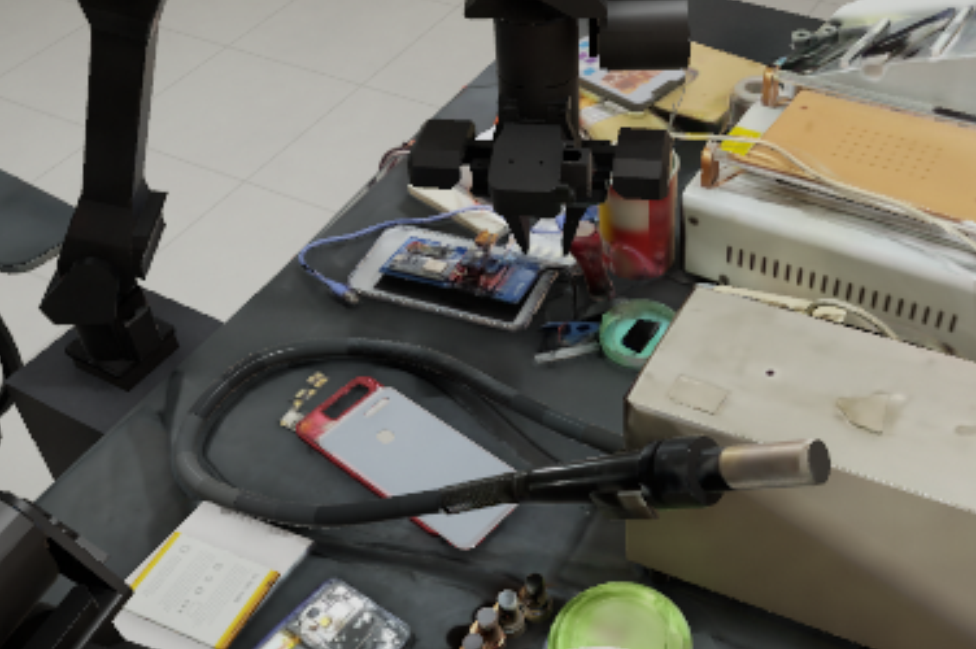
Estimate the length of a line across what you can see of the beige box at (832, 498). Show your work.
Physical size ≈ 19.0 cm
Edges: (798, 620), (878, 335)
Size in pixels = √((878 − 798)² + (620 − 335)²) = 296 px
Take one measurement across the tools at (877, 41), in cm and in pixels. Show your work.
Physical size ≈ 16.4 cm
Edges: (789, 55), (959, 29)
Size in pixels = √((959 − 789)² + (55 − 29)²) = 172 px
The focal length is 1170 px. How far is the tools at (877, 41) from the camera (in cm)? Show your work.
Distance = focal length × physical size / size in pixels = 1170 × 16.4 / 172 = 111.6 cm
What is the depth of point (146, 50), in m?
0.772
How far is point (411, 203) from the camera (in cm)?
111.9
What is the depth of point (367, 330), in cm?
98.8
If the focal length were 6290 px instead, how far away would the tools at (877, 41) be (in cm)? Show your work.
Distance = focal length × physical size / size in pixels = 6290 × 16.4 / 172 = 599.7 cm
